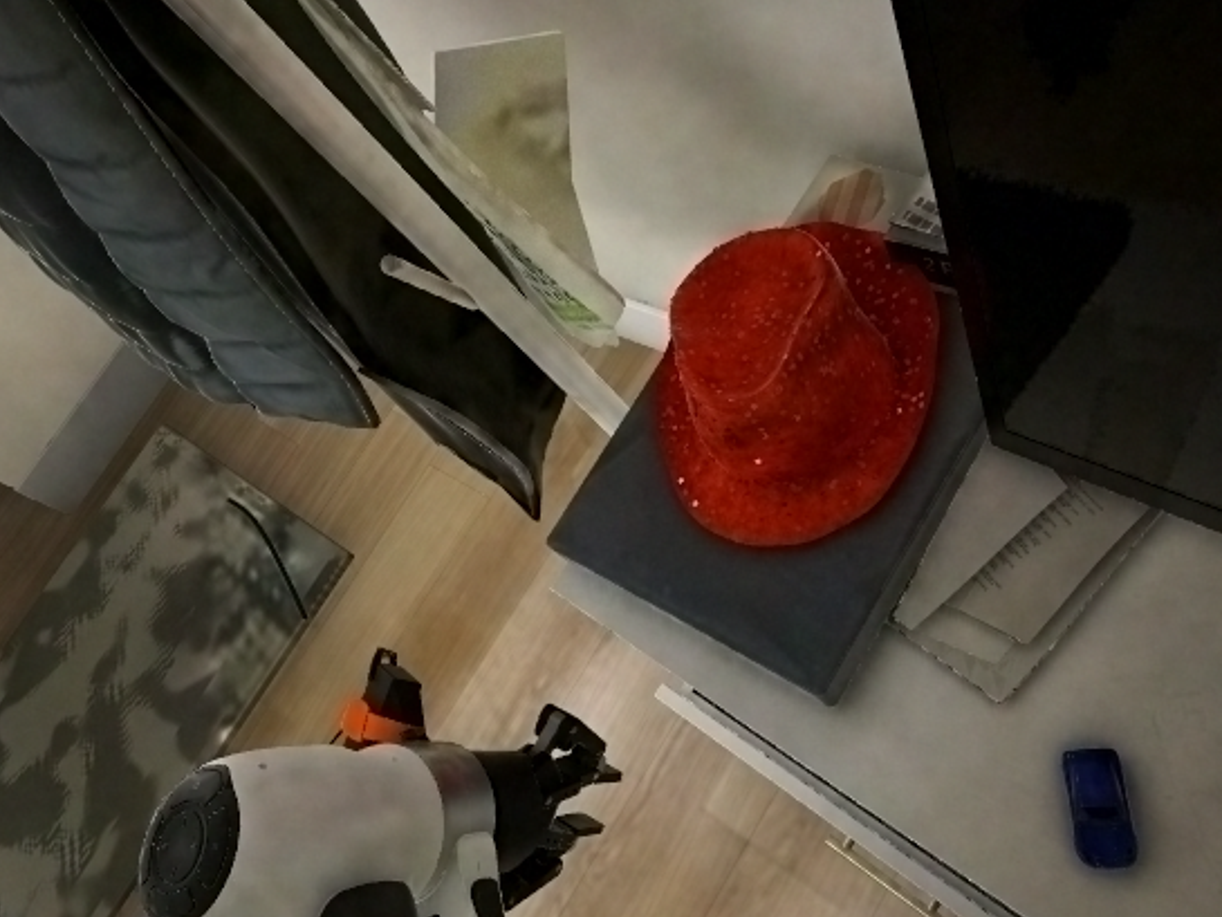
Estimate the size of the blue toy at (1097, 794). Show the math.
True size ≈ 6.8 cm
Endpoints: (1090, 747), (1110, 869)
Apparent size = √((1110 - 1090)² + (869 - 747)²) = 124 px
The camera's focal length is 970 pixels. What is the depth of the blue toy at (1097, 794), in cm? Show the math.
Depth = focal length × true size / apparent size = 970 × 6.8 / 124 = 53.2 cm
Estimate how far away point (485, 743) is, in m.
1.511
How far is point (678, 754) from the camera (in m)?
1.360
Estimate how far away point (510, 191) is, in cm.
97.6
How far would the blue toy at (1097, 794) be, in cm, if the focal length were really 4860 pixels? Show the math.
Depth = focal length × true size / apparent size = 4860 × 6.8 / 124 = 266.5 cm
